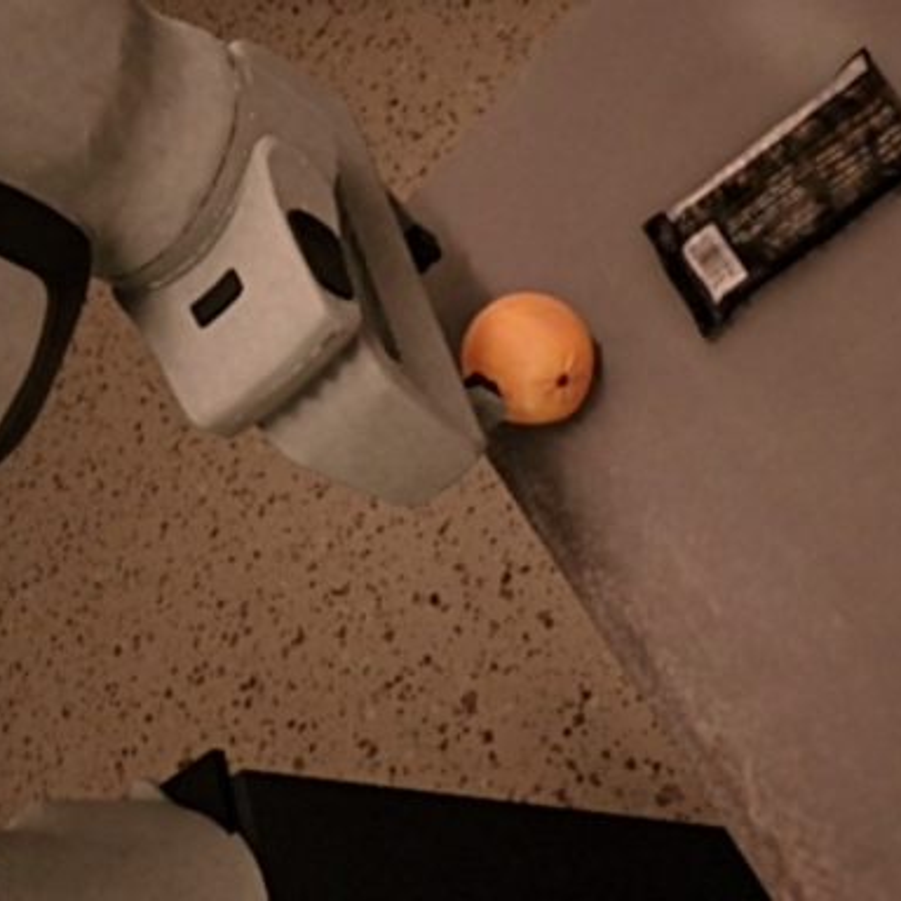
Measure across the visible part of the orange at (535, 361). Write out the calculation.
Physical size ≈ 5.8 cm
Edge pixels: (486, 309), (577, 405)
Apparent size = sqrt((577 - 486)^2 + (405 - 309)^2) = 132 px
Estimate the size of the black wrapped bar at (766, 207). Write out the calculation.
Physical size ≈ 11.6 cm
Edge pixels: (672, 283), (900, 100)
Apparent size = sqrt((900 - 672)^2 + (283 - 100)^2) = 292 px
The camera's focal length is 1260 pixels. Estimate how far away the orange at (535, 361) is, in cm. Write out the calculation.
Distance from the camera = focal length * physical size / apparent size = 1260 * 5.8 / 132 = 55.4 cm
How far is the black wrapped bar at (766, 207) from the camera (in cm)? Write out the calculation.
Distance from the camera = focal length * physical size / apparent size = 1260 * 11.6 / 292 = 50.1 cm
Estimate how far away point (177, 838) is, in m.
0.618
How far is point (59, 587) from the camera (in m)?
2.312
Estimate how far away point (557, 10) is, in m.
1.887
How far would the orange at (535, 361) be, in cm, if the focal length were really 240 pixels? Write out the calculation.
Distance from the camera = focal length * physical size / apparent size = 240 * 5.8 / 132 = 10.5 cm
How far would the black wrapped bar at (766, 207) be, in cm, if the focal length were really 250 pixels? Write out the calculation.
Distance from the camera = focal length * physical size / apparent size = 250 * 11.6 / 292 = 9.9 cm
